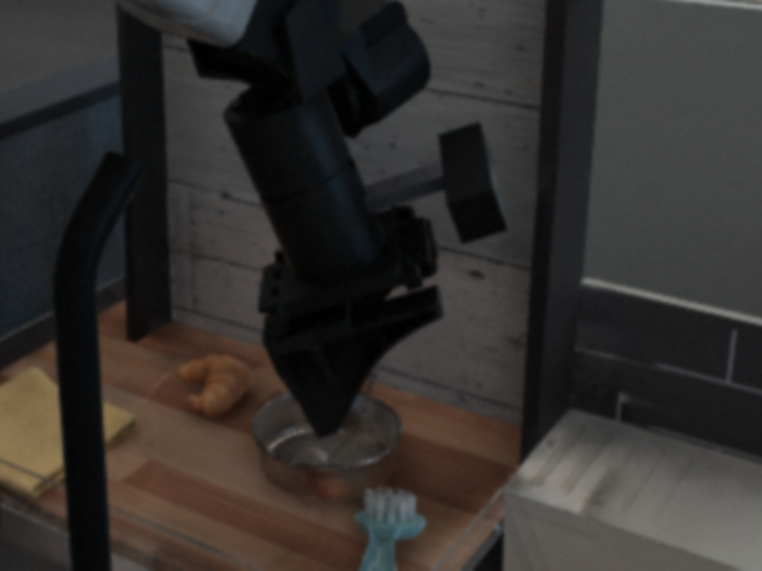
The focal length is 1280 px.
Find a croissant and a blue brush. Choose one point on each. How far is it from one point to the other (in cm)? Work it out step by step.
Croissant: at (229, 370), depth: about 90.4 cm
Blue brush: at (389, 523), depth: about 73.8 cm
Offset in the image plane: about 11.4 cm
Depth offset = 90.4 - 73.8 = 16.6 cm
Straight-line distance = sqrt(offset in the image plane^2 + depth offset^2) = sqrt(11.4^2 + 16.6^2) = 20.1 cm
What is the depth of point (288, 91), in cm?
64.7
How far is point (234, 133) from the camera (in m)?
0.68
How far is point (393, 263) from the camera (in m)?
0.69
